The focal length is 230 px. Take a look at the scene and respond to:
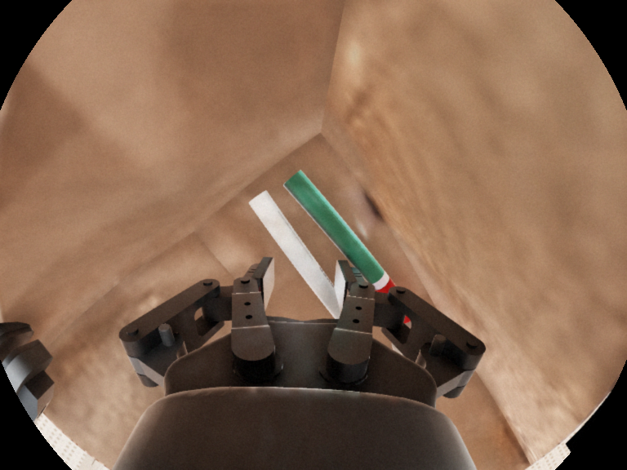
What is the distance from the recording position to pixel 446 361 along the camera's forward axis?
2.62 inches

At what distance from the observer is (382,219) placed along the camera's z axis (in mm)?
160

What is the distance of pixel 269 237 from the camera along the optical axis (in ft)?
0.541

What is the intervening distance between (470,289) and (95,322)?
0.142 m

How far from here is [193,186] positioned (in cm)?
6.5

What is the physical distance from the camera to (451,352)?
0.067 metres

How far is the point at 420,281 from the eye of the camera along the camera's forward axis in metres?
0.174

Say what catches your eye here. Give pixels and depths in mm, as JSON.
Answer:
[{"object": "green marker", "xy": [309, 193], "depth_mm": 141}, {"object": "white marker", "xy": [291, 240], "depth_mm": 150}]

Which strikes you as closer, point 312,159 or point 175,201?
point 175,201

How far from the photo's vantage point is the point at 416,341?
0.086m

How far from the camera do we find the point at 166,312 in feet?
0.252

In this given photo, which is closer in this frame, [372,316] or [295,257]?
[372,316]

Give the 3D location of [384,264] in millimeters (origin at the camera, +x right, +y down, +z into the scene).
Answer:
(54, 23, 170)

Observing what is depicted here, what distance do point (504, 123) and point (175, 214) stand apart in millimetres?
92

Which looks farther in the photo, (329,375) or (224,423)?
(329,375)

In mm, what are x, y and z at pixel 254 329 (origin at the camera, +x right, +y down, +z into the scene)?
(-18, 28, 65)

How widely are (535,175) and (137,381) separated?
130 millimetres

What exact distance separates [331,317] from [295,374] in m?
0.132
